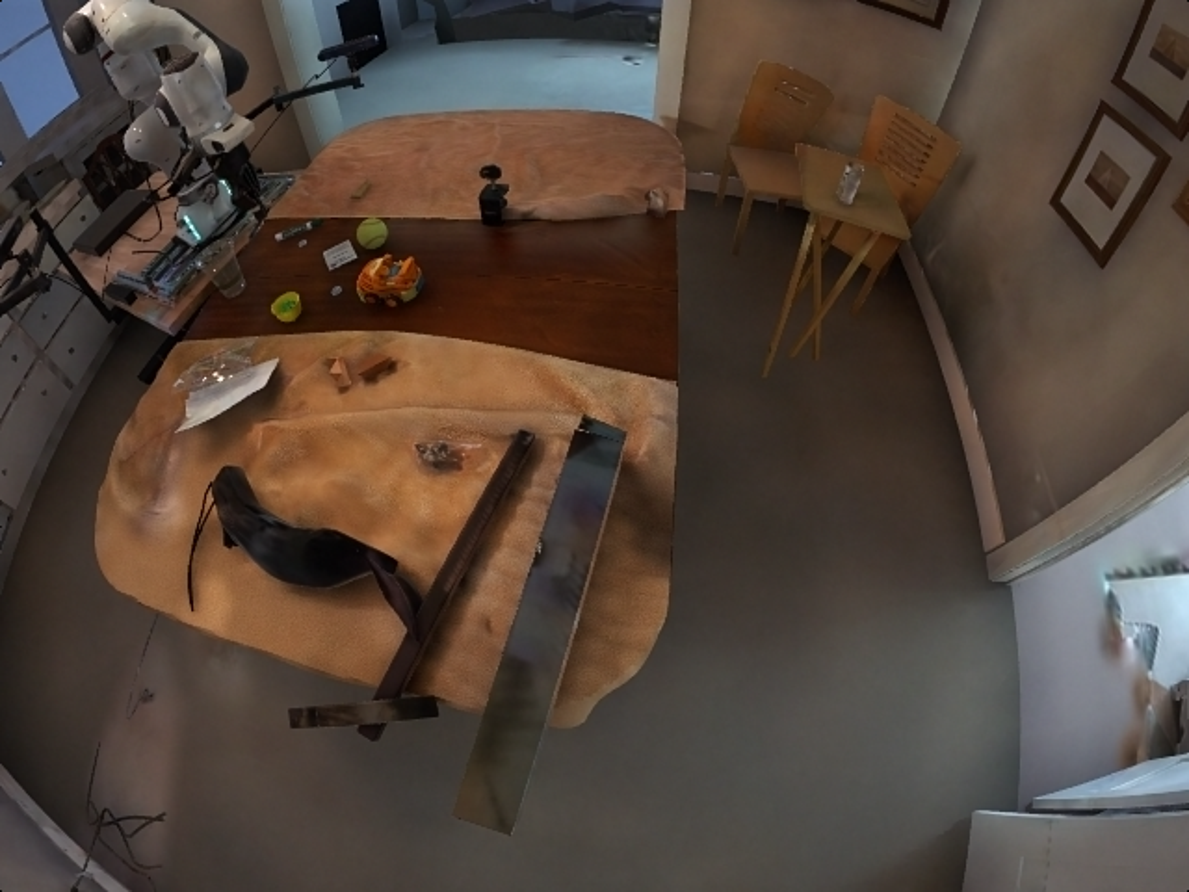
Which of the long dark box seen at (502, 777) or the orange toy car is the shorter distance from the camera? the long dark box
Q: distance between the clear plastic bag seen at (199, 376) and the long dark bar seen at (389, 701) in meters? 0.641 m
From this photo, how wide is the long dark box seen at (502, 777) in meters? 0.065 m
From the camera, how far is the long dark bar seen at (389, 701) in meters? 0.478 m
